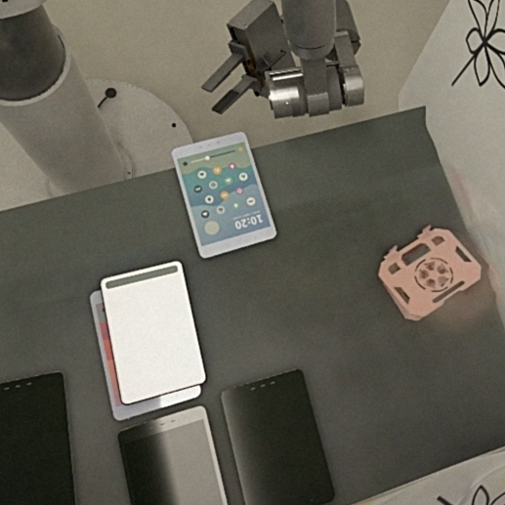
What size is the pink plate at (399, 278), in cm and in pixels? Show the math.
True span ≈ 15.0 cm
Edges: (389, 294), (462, 245)
Apparent span = √((462 − 389)² + (294 − 245)²) = 88 px
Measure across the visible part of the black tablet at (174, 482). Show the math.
True span ≈ 13.5 cm
Edges: (128, 493), (220, 472)
Apparent span = √((220 − 128)² + (493 − 472)²) = 94 px
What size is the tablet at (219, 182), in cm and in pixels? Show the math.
True span ≈ 20.2 cm
Edges: (207, 139), (239, 249)
Apparent span = √((239 − 207)² + (249 − 139)²) = 115 px
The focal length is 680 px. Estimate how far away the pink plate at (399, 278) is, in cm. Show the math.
Distance = focal length × true span ÷ apparent span = 680 × 15.0 ÷ 88 = 115.9 cm
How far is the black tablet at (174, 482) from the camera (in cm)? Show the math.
Distance = focal length × true span ÷ apparent span = 680 × 13.5 ÷ 94 = 97.7 cm
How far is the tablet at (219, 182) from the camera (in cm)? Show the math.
Distance = focal length × true span ÷ apparent span = 680 × 20.2 ÷ 115 = 119.4 cm
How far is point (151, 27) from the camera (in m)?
2.07
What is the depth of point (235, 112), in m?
2.02
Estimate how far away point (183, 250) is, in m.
1.13
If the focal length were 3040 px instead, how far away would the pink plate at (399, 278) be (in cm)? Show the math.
Distance = focal length × true span ÷ apparent span = 3040 × 15.0 ÷ 88 = 518.2 cm
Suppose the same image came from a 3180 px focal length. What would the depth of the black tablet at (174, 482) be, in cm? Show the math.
Distance = focal length × true span ÷ apparent span = 3180 × 13.5 ÷ 94 = 456.7 cm
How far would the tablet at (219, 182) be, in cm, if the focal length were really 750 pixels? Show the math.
Distance = focal length × true span ÷ apparent span = 750 × 20.2 ÷ 115 = 131.7 cm
